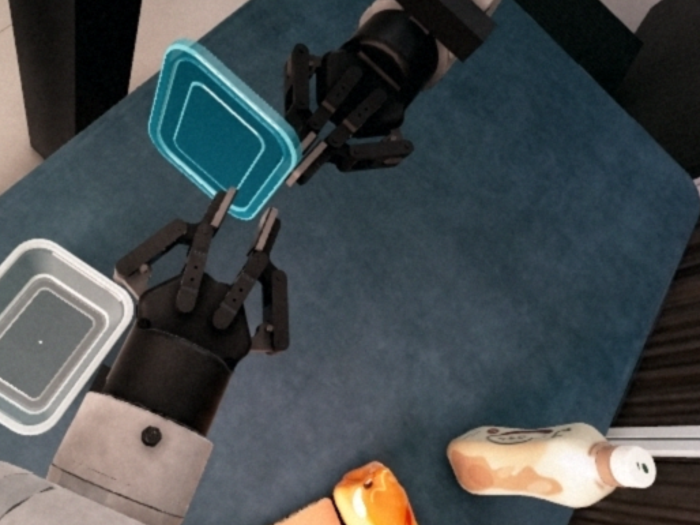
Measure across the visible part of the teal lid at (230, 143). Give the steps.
Actual size: about 11.7 cm
Opposite edges: (159, 79), (278, 186)
Apparent size = sqrt((278 - 159)^2 + (186 - 79)^2) = 160 px
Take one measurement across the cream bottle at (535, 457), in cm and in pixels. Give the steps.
Actual size: about 6.2 cm
Opposite edges: (534, 429), (537, 497)
Apparent size = sqrt((537 - 534)^2 + (497 - 429)^2) = 68 px
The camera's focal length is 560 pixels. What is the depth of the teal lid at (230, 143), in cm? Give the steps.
Distance from the camera = focal length * actual size / apparent size = 560 * 11.7 / 160 = 41.0 cm
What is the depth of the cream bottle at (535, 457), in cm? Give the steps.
Distance from the camera = focal length * actual size / apparent size = 560 * 6.2 / 68 = 51.1 cm
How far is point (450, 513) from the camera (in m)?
0.61
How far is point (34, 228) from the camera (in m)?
0.55
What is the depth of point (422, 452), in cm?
61.6
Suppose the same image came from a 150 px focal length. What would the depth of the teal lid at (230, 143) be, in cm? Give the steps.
Distance from the camera = focal length * actual size / apparent size = 150 * 11.7 / 160 = 11.0 cm
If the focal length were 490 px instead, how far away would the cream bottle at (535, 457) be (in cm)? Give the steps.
Distance from the camera = focal length * actual size / apparent size = 490 * 6.2 / 68 = 44.7 cm
